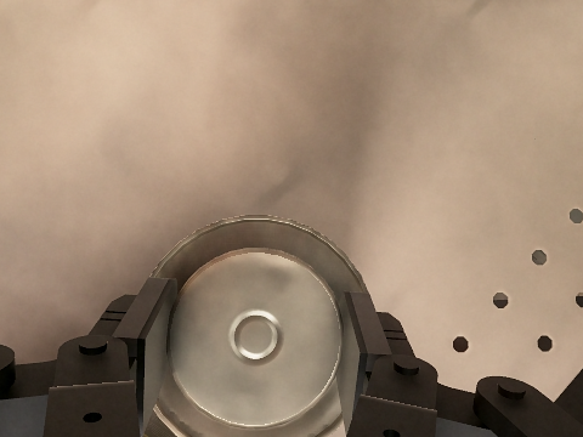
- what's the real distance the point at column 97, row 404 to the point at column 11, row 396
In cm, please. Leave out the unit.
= 2.7
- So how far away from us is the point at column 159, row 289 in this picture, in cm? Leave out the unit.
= 14.6
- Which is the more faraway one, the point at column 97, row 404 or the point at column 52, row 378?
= point at column 52, row 378
